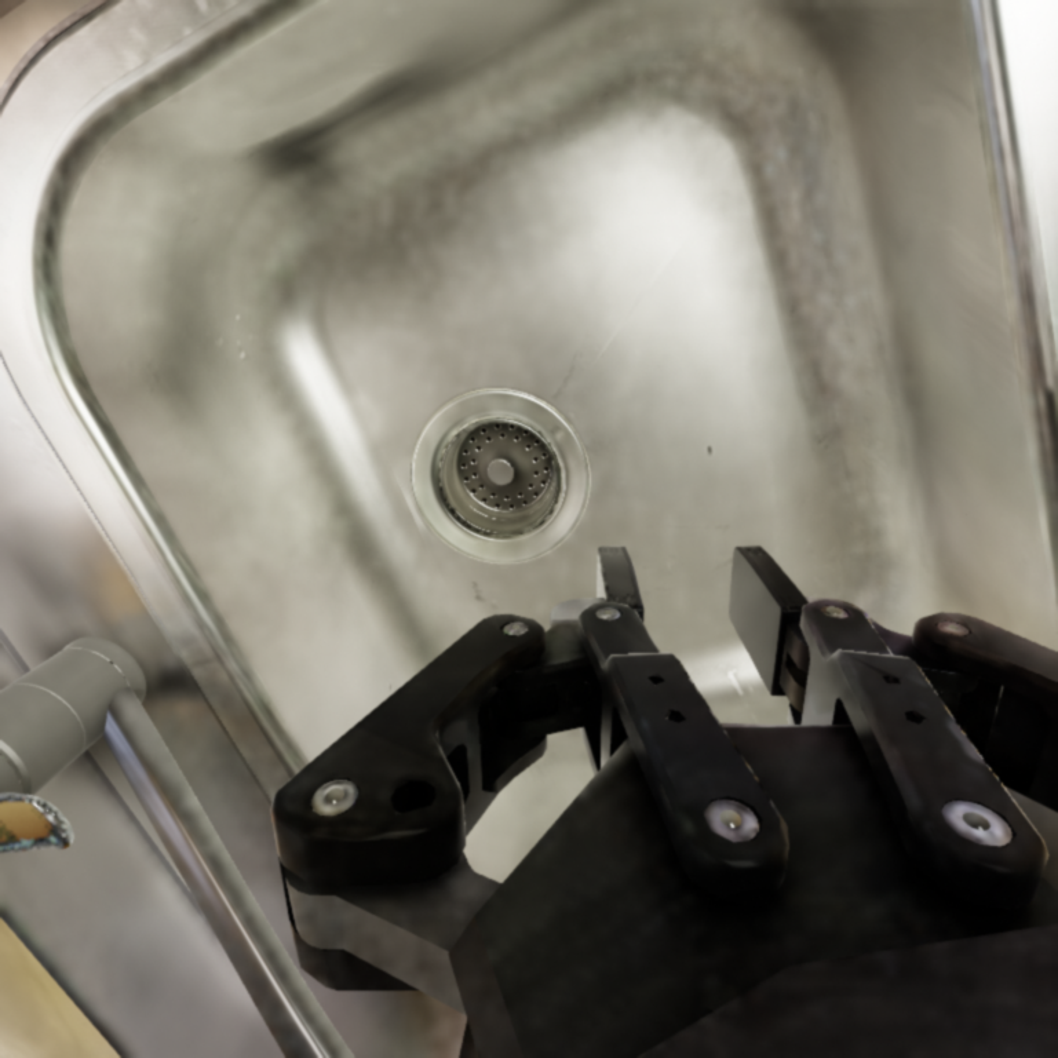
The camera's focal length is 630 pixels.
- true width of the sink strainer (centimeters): 8.0
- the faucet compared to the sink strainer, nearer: faucet
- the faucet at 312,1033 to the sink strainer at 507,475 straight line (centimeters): 29.8
